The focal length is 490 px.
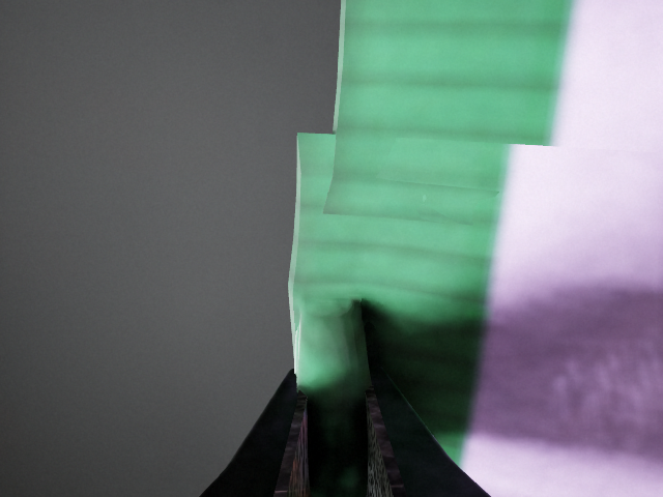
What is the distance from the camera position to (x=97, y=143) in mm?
1219

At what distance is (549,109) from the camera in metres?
0.068

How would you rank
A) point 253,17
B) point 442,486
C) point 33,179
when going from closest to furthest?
point 442,486, point 253,17, point 33,179

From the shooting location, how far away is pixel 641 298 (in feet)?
0.242

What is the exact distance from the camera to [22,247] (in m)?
1.355

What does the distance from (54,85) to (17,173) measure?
0.263 metres

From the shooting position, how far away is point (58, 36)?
1.102m

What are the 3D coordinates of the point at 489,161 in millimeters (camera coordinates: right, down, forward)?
(23, -13, 71)

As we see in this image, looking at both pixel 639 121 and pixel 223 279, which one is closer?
pixel 639 121

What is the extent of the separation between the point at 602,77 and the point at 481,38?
1.7cm

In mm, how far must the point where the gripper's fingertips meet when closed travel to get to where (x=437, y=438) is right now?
22

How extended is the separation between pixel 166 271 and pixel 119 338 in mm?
296

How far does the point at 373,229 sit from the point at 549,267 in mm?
27

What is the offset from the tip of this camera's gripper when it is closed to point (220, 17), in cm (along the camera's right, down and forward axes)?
(-24.6, -53.8, 99.1)

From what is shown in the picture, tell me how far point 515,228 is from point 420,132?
0.020 meters

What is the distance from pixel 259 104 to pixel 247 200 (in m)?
0.253

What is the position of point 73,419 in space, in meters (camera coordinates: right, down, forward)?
(-0.875, 0.581, 1.672)

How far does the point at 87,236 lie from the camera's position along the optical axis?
1341 mm

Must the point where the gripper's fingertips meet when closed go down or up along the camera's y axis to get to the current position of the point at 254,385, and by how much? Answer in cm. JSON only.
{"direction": "down", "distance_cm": 41.9}

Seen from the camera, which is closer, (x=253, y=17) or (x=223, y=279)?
(x=253, y=17)

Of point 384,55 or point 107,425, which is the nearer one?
point 384,55

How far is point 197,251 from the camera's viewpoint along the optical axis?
1366mm

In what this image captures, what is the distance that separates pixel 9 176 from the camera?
1257 millimetres

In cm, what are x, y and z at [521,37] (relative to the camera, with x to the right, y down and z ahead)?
(2.6, -2.9, 6.7)

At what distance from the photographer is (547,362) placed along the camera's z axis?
8.3 centimetres

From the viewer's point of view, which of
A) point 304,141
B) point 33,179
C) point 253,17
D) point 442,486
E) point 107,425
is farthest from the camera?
point 107,425

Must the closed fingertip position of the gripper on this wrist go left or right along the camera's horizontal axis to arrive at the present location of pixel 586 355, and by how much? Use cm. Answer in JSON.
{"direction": "right", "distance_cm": 4.1}
